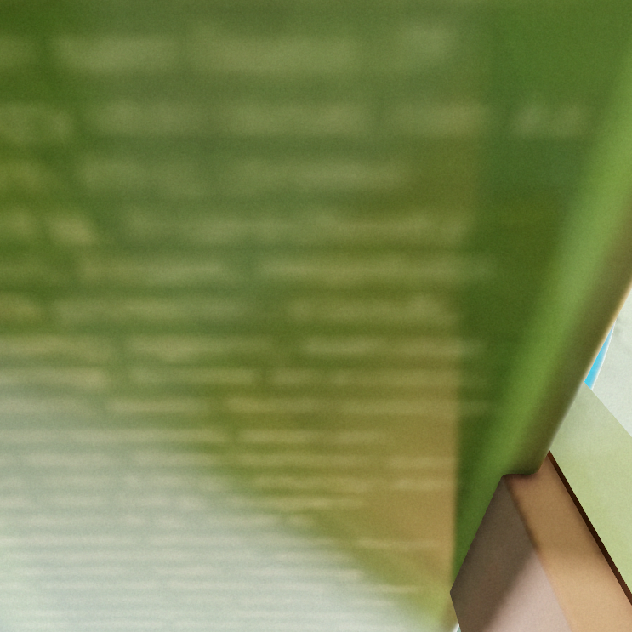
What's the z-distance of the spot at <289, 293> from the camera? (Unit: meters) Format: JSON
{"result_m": 0.039}
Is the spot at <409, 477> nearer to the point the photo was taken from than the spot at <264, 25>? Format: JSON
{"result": false}
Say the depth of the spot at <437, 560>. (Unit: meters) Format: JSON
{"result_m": 0.062}
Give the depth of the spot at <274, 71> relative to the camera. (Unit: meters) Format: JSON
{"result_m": 0.030}
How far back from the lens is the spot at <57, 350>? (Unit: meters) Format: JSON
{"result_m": 0.042}
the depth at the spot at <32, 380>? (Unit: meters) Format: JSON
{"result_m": 0.044}
